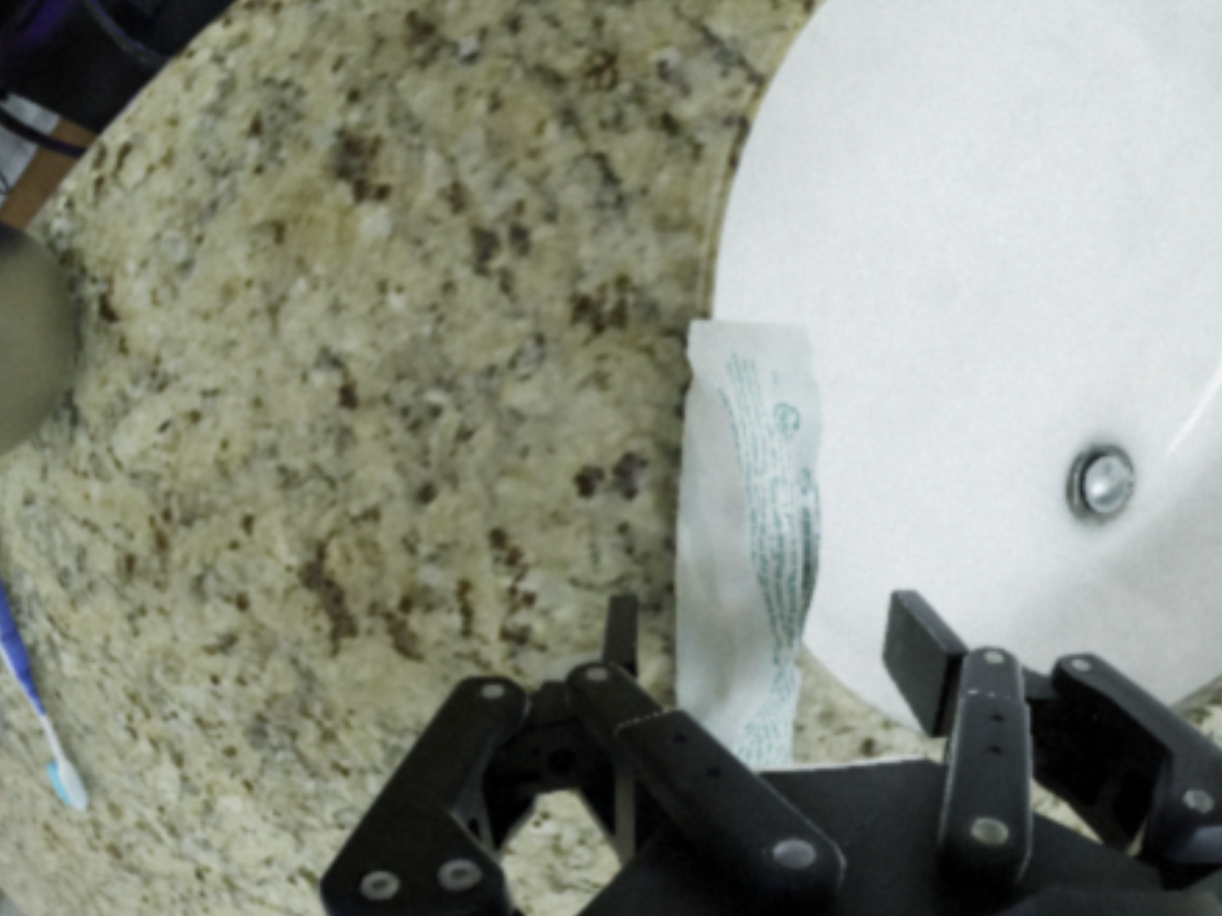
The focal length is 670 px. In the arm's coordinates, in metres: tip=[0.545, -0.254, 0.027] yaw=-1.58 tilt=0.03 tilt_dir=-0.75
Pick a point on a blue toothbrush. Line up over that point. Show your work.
Blue toothbrush: at (9, 641)
Spot straight below the gripper: (746, 582)
Gap right in the image ≈ -0.299 m
Gap up in the image ≈ -0.027 m
Image right, in the arm's axes = (cos(yaw), sin(yaw)) = (cos(-1.58), sin(-1.58)) = (-0.009, -1.000)
Image up, in the arm's axes = (-sin(yaw), cos(yaw)) = (1.000, -0.009)
Move = gap right × image right + gap up × image up = -0.299 × (-0.009, -1.000) + (-0.027) × (1.000, -0.009) = (-0.024, 0.299) m
New position = tip + move = (0.545, -0.254) + (-0.024, 0.299) = (0.521, 0.045) m
Length of the move = √((-0.024)² + 0.299²) = 0.300 m
Lined up before the move (within 0.02 m)? 0.300 ≥ 0.02, so no
